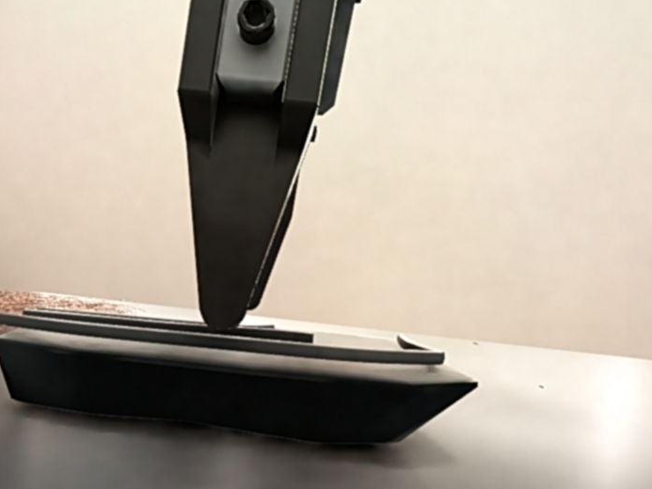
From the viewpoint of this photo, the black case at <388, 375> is 9 cm away.
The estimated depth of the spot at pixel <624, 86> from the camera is 130 cm.
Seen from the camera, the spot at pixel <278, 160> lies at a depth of 7 cm.
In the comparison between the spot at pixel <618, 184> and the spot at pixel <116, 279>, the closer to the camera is the spot at pixel <618, 184>.
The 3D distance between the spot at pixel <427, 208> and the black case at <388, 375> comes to 130 cm.
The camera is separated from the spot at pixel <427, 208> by 136 cm.
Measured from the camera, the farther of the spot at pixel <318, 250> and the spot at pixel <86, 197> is the spot at pixel <86, 197>.
